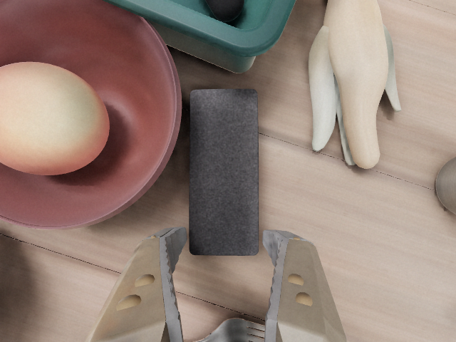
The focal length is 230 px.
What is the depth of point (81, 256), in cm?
19.2
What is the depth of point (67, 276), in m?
0.192
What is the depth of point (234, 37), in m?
0.125
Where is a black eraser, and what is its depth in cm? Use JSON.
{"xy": [213, 149], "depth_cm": 16.6}
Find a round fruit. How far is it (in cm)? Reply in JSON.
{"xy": [71, 129], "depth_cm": 13.6}
